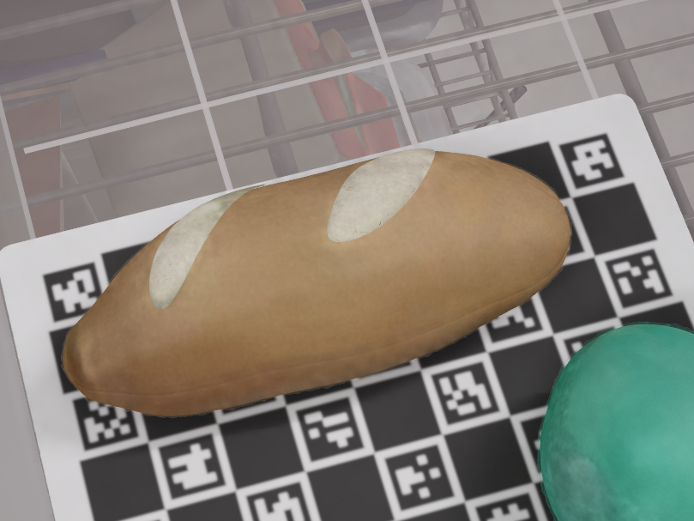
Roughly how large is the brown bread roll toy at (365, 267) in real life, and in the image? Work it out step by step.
Real size ≈ 13.8 cm
Opposite edges: (62, 343), (570, 217)
Size in the image = √((570 − 62)² + (343 − 217)²) = 523 px
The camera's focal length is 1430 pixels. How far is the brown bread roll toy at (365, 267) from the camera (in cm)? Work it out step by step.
Distance from the camera = focal length × real size / size in the image = 1430 × 13.8 / 523 = 37.7 cm
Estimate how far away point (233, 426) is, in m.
0.401
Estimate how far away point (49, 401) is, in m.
0.403
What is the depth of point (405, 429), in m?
0.400
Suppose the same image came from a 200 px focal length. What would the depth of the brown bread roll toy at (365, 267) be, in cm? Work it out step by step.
Distance from the camera = focal length × real size / size in the image = 200 × 13.8 / 523 = 5.3 cm
